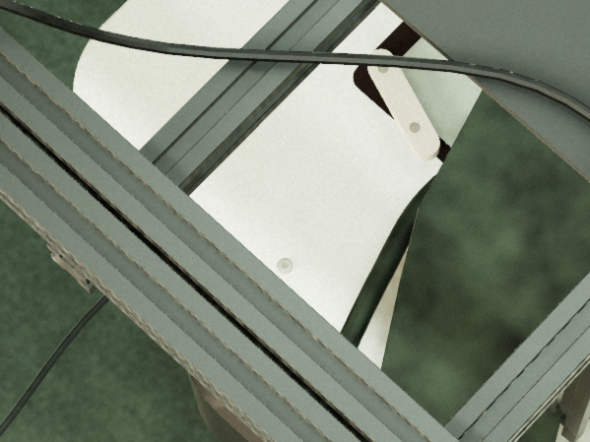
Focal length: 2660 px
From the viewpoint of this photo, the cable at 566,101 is 1.41 m away.
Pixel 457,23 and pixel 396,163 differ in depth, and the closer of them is pixel 457,23.
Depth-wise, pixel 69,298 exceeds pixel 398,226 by 0.51 m.
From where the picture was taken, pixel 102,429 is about 2.17 m away.
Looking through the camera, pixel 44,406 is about 2.18 m away.
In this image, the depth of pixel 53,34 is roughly 2.27 m.
